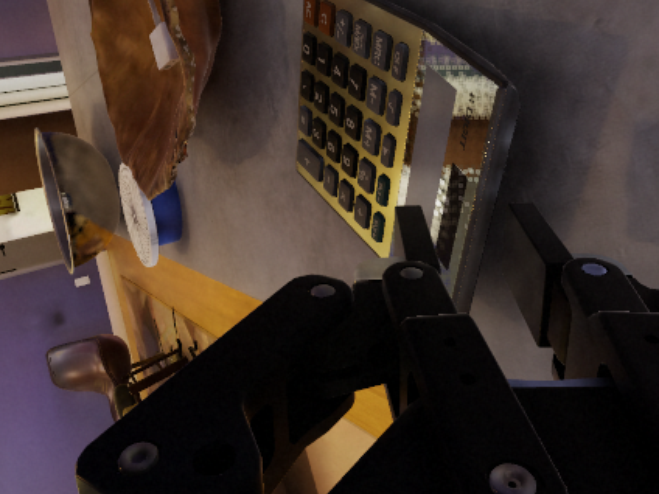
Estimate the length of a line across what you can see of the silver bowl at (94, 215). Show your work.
Physical size ≈ 16.0 cm
Edges: (66, 133), (96, 254)
Size in the image = √((96 - 66)² + (254 - 133)²) = 125 px
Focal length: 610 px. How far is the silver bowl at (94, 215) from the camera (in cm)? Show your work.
Depth = focal length × physical size / size in the image = 610 × 16.0 / 125 = 78.1 cm
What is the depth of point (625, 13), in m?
0.156
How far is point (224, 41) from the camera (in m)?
0.388
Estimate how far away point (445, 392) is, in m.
0.083
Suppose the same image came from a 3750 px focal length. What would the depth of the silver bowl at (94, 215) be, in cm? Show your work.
Depth = focal length × physical size / size in the image = 3750 × 16.0 / 125 = 480.0 cm
